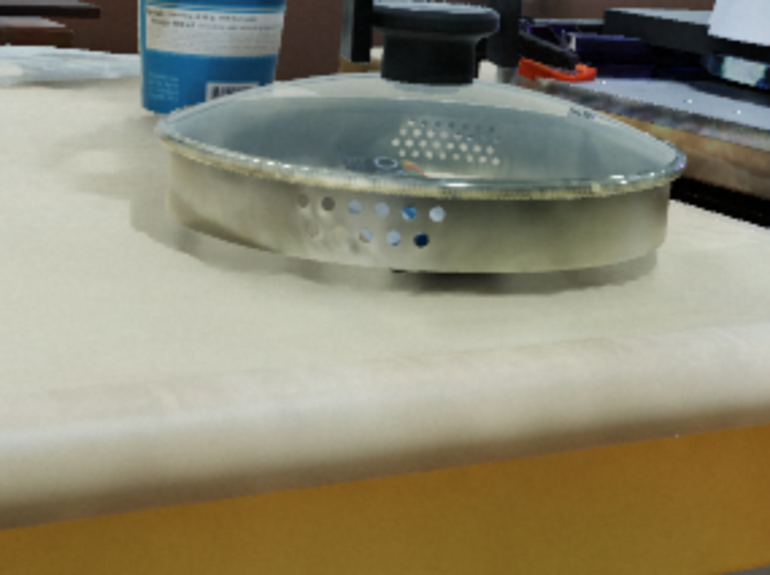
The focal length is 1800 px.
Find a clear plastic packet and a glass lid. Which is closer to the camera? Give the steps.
Clear plastic packet: pixel (4, 68), depth ≈ 105.0 cm
Glass lid: pixel (260, 144), depth ≈ 63.7 cm
Comparison: 63.7 < 105.0
Closer to the camera: glass lid
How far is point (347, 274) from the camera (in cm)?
63.7
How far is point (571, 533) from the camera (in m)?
0.618
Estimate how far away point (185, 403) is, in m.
0.479
